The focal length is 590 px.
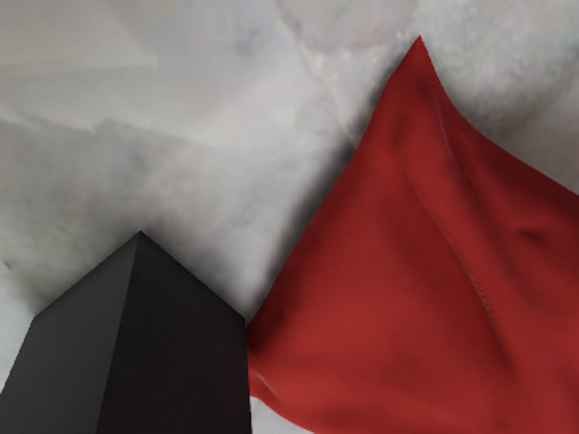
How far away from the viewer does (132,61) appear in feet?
1.595

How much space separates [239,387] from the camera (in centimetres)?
50.7

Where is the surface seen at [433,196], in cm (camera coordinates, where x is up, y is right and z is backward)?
(1.6, 11.4, -45.8)

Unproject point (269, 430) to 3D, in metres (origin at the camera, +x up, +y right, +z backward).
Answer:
(-0.252, -0.022, -0.692)

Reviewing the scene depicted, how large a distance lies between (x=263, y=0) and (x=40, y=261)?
305 mm

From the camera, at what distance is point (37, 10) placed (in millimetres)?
464

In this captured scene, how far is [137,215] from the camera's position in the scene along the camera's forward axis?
21.57 inches

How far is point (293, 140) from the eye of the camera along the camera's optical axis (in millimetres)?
529

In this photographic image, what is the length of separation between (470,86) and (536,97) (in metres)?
0.068

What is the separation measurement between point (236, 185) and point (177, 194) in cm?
5.3

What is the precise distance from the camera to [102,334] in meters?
0.438

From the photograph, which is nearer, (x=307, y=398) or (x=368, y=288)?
(x=368, y=288)

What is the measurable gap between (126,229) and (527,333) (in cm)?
35.7

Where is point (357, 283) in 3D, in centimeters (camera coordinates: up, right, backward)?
(-5.7, 5.8, -49.6)

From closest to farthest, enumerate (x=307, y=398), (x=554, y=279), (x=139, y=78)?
(x=554, y=279)
(x=139, y=78)
(x=307, y=398)

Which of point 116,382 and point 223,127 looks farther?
point 223,127

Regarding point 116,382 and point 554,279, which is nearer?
point 116,382

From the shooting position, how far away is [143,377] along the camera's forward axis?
41.1cm

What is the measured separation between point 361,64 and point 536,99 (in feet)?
0.560

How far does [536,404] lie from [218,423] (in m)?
0.241

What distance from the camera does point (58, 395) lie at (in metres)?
0.415

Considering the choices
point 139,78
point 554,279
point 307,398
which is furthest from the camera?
point 307,398

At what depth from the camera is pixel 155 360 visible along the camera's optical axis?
1.428ft
